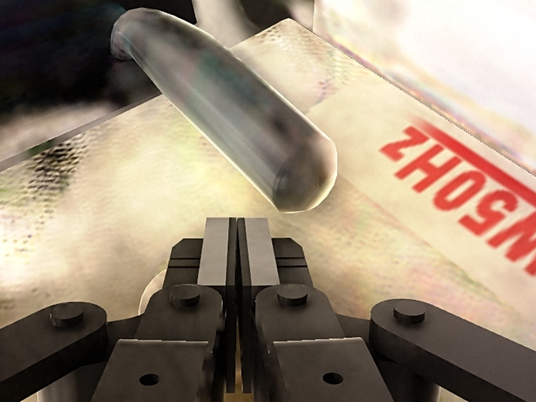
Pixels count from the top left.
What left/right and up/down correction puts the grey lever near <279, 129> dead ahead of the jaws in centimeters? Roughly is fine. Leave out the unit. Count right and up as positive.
(+1, +3)
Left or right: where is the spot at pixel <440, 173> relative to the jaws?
right
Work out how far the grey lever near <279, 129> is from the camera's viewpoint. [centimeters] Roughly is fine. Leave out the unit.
16
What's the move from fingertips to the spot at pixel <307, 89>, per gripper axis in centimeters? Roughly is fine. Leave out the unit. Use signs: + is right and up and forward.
(+2, +3, +8)
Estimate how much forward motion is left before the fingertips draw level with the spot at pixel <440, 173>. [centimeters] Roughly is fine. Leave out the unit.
5
